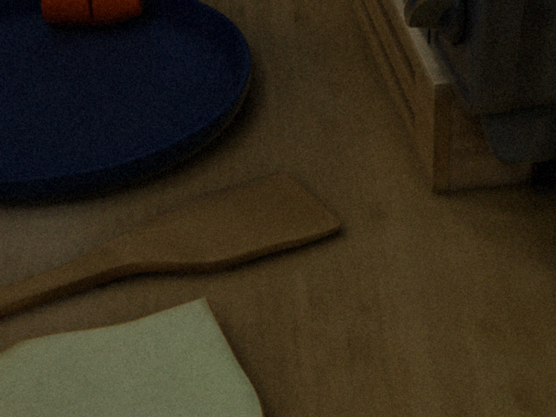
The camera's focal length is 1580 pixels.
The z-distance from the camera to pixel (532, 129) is 77.1 centimeters.
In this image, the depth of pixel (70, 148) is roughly 87.7 centimeters.
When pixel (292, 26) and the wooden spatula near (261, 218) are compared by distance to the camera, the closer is the wooden spatula near (261, 218).
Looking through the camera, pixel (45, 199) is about 83.0 centimeters away.
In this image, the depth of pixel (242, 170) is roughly 85.7 centimeters.
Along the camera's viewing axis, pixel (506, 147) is 77.5 centimeters out.
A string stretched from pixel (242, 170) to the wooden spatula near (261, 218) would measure 6.1 centimeters.
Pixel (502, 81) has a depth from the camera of 74.5 centimeters.
